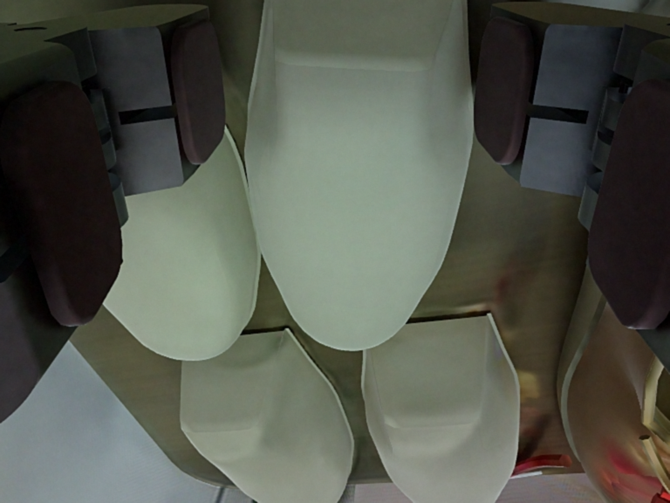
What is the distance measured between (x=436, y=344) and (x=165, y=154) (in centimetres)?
15.3

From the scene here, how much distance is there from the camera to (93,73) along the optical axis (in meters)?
0.092

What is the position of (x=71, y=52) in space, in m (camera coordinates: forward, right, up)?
(0.073, -0.036, 0.027)

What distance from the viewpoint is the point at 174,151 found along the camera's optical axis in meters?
0.114

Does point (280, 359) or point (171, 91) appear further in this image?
point (280, 359)

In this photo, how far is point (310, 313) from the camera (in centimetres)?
20.2

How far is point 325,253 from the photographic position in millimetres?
170

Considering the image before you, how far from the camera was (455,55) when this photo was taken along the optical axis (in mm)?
155

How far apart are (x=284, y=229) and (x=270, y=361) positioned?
9.5 cm

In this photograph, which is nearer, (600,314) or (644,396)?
(644,396)

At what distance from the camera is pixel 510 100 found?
113mm

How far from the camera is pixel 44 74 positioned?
2.60 inches

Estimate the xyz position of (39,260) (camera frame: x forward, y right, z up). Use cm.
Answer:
(6.2, -3.4, -0.1)

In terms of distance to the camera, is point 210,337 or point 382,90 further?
point 210,337

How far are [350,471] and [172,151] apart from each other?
266 millimetres

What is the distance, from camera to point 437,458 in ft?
0.725

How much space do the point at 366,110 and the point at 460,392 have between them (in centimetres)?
12.9

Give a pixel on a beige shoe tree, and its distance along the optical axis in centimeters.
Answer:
(405, 116), 13.1 centimeters
